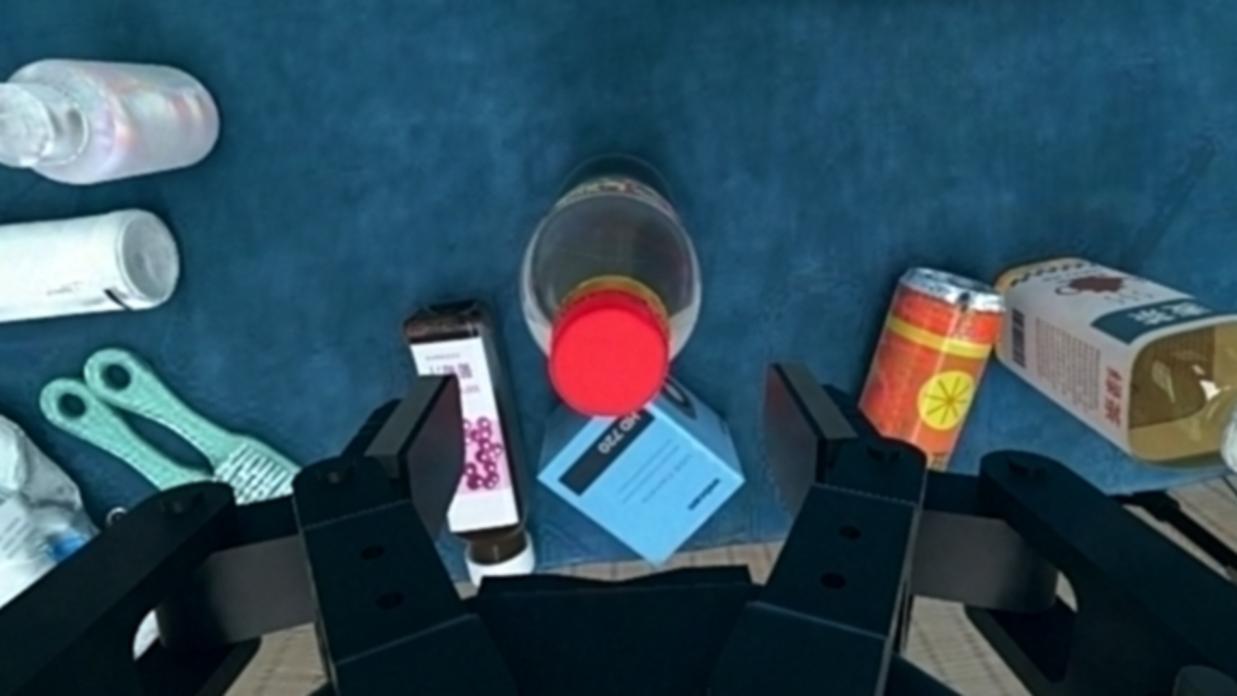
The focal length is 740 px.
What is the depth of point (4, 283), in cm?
36.4
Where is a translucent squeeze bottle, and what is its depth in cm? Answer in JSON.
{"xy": [142, 133], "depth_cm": 32.6}
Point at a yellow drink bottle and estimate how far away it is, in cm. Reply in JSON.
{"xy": [1142, 368], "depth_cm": 31.3}
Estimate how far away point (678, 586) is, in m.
0.08
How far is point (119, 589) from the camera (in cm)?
8.1
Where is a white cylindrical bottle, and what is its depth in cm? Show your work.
Pixel: (142, 262)
Edges: (12, 224), (22, 317)
Size in the image = √((22 − 12)² + (317 − 224)²) = 94 px
Real size ≈ 4.7 cm
Distance = focal length × real size ÷ size in the image = 740 × 4.7 ÷ 94 = 37.0 cm
